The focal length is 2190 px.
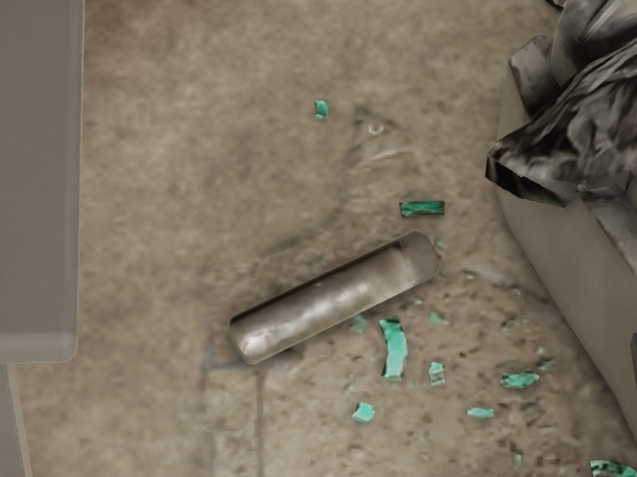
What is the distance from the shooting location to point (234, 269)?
5.031ft

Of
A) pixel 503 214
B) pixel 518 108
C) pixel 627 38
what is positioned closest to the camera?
pixel 627 38

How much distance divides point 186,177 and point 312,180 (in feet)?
0.298

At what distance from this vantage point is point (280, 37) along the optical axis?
5.433ft

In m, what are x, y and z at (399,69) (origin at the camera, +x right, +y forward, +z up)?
(0.061, 1.642, 0.127)

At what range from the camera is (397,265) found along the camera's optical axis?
1.501m

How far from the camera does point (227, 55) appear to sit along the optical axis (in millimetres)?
1645

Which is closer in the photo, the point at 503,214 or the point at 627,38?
the point at 627,38

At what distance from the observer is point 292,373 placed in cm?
148.6

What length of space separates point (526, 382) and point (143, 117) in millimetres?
351

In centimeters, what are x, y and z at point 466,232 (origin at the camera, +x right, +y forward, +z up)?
(10.5, 155.7, 0.4)

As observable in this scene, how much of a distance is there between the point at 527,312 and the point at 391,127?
0.185m

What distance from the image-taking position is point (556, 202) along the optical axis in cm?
142.8

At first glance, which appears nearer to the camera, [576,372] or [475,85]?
[576,372]

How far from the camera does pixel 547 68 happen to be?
1.459 meters

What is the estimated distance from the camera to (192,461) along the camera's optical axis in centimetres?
144.5

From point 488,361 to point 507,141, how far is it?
16.4 centimetres
